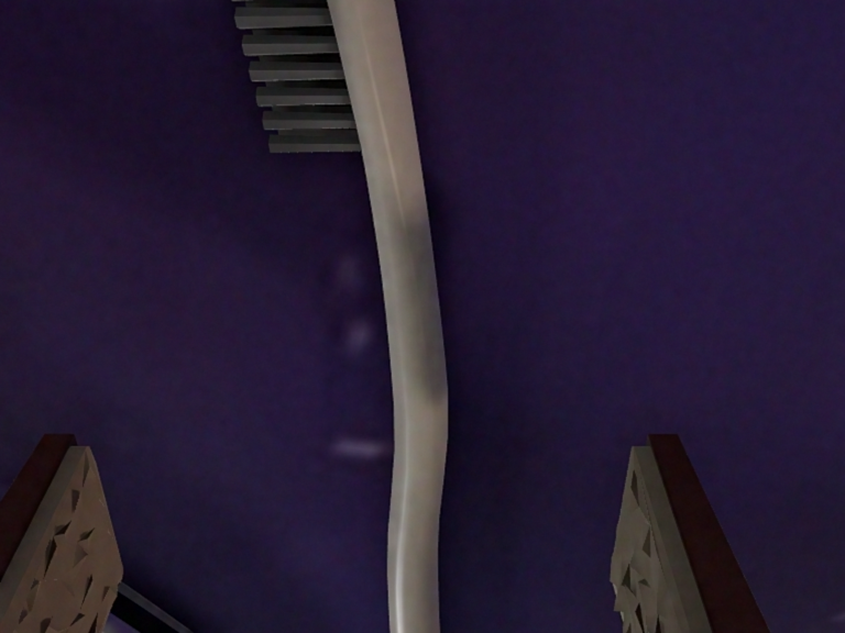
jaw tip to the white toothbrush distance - 5.3 centimetres
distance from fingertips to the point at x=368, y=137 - 4.6 centimetres
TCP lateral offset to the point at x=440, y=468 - Right: 1.0 centimetres
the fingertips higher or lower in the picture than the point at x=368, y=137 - Lower
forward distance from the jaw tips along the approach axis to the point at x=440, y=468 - 1.8 centimetres
